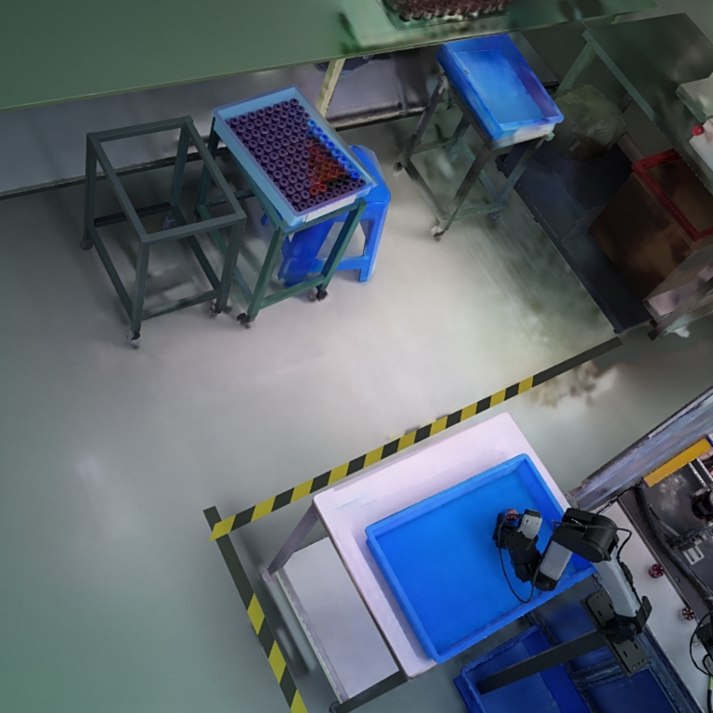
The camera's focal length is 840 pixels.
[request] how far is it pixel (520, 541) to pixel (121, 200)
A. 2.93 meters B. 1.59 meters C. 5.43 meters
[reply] B.
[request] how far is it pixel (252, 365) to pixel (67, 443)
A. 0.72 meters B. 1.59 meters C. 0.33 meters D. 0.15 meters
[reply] A.
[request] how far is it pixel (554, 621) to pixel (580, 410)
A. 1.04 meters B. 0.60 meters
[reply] A.
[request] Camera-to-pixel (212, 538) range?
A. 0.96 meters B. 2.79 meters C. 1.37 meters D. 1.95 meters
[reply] B.
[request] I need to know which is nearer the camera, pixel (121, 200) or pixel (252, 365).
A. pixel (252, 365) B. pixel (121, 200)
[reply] B.
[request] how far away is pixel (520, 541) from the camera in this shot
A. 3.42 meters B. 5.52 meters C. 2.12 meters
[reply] C.
